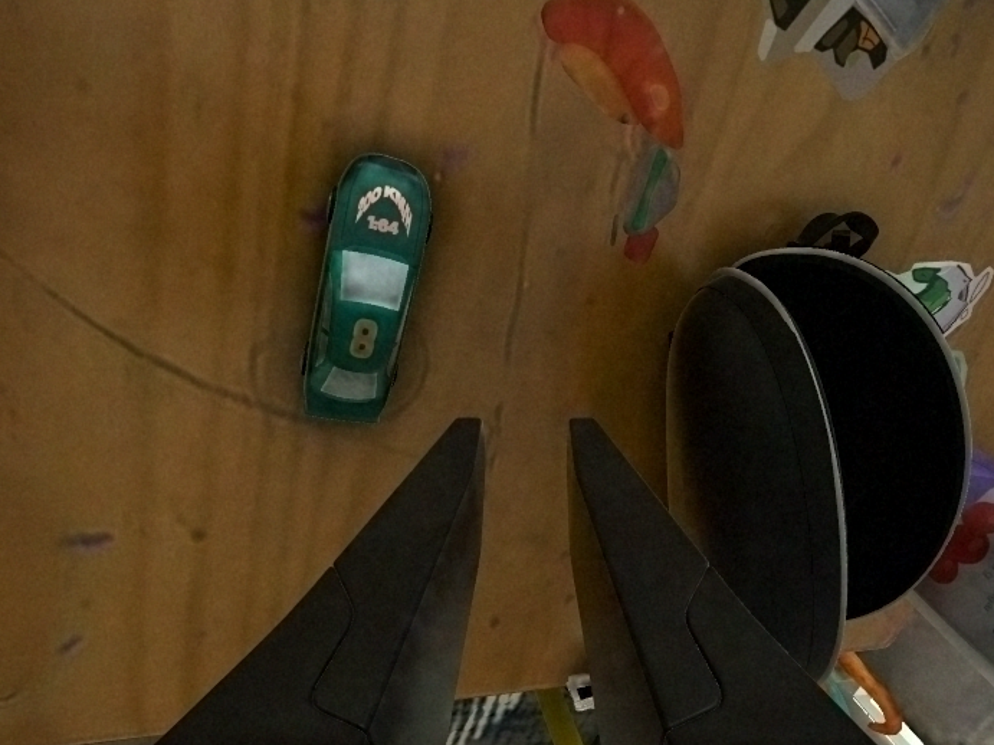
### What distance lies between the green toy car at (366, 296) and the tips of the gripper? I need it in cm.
7

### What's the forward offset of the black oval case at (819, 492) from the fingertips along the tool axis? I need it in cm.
3

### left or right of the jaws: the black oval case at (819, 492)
right

